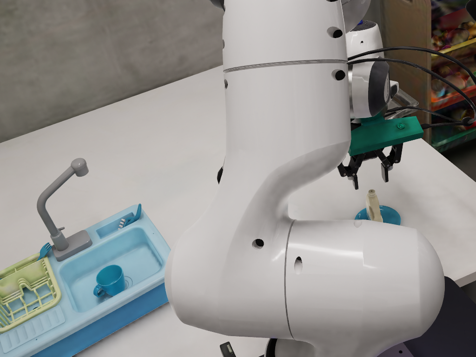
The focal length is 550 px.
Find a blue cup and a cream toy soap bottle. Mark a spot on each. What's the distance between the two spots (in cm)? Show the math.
Blue cup: at (110, 277), depth ~ 119.3 cm
Cream toy soap bottle: at (373, 201), depth ~ 115.4 cm
Gap across the image ~ 58.4 cm
Depth gap = 119.3 - 115.4 = 3.9 cm
Distance = sqrt(gap across the image**2 + depth gap**2) = sqrt(58.4**2 + 3.9**2) = 58.5 cm
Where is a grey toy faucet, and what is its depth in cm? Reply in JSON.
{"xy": [71, 248], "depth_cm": 120.0}
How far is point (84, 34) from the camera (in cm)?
179.2
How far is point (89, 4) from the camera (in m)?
1.748
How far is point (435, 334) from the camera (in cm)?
85.2
